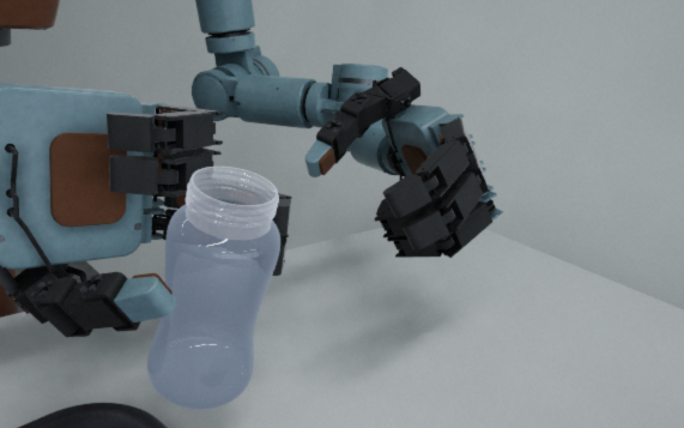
**Question:** For this image, is the clear plastic baby bottle at (206,279) less than 14 centimetres away from the camera?
**Answer:** nope

**Question:** Say how far the point at (146,423) is from the clear plastic baby bottle at (206,279). A rough figure will do.
**Answer:** 12 centimetres

**Question:** How far apart, point to point, are the point at (550,289) and the point at (376,260)? A rough figure will do.
**Answer:** 23 centimetres

**Question:** Let me check the distance from the point at (405,349) to the point at (587,284). A rough figure will do.
**Answer:** 36 centimetres

**Question:** The point at (128,362) — depth? A rough figure will do.
**Answer:** 42 centimetres

**Question:** How far does the camera sit from the point at (405,349)? A rough figure will do.
**Answer:** 51 centimetres

